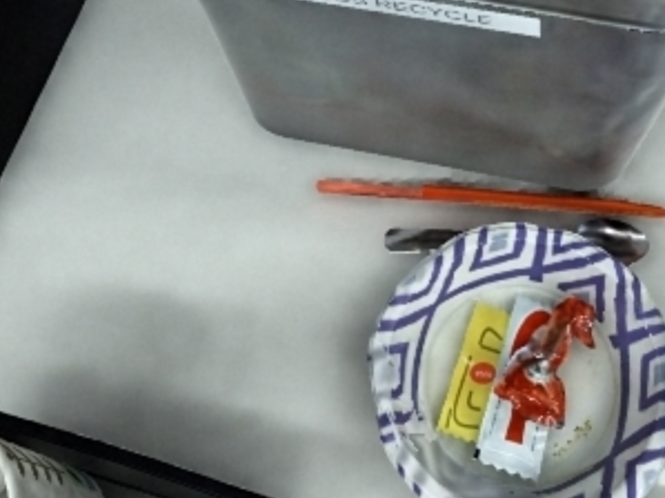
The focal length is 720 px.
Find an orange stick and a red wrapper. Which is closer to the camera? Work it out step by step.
Orange stick: at (501, 201), depth ≈ 40.9 cm
Red wrapper: at (546, 343), depth ≈ 37.0 cm
Depths: 37.0 < 40.9
Closer: red wrapper
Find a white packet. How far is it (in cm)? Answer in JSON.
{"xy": [505, 427], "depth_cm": 36.2}
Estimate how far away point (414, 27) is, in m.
0.304
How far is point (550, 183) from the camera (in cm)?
42.0
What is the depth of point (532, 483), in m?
0.355
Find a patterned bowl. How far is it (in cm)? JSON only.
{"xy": [408, 390], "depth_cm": 36.0}
